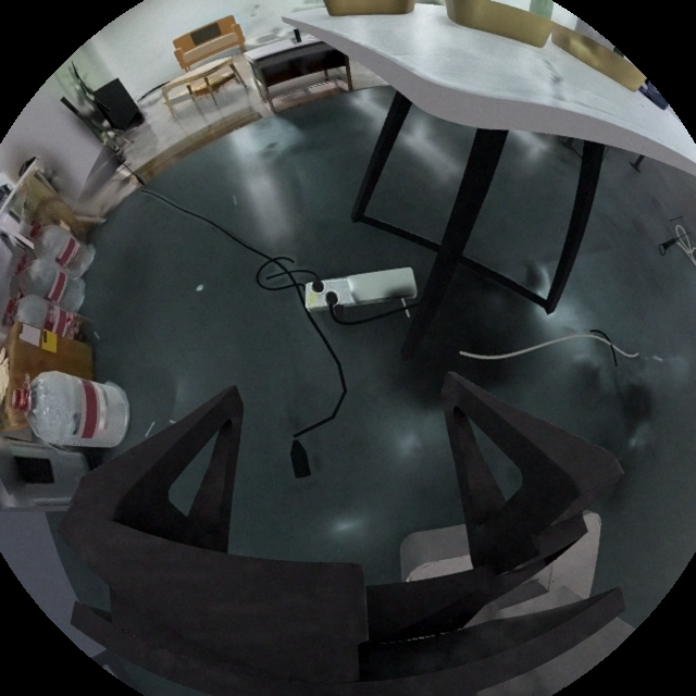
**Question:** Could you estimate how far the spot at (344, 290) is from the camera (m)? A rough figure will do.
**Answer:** 0.83 metres

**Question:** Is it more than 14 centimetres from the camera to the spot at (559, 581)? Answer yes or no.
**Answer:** yes

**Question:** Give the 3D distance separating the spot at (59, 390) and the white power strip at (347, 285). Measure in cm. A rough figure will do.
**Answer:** 101 centimetres

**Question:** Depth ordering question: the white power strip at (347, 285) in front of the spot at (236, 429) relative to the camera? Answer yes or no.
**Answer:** no

